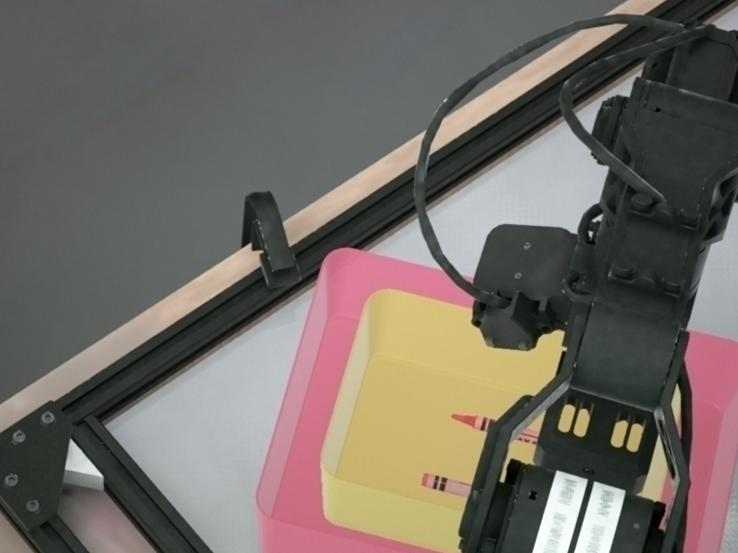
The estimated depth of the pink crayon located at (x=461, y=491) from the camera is 1.6 m.
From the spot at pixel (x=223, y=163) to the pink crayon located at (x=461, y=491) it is 1.1 m.
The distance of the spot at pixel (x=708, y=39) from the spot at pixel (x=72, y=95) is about 1.3 m.
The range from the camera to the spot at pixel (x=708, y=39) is 1.4 m.
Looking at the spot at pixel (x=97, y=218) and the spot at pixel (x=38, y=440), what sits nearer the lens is the spot at pixel (x=38, y=440).
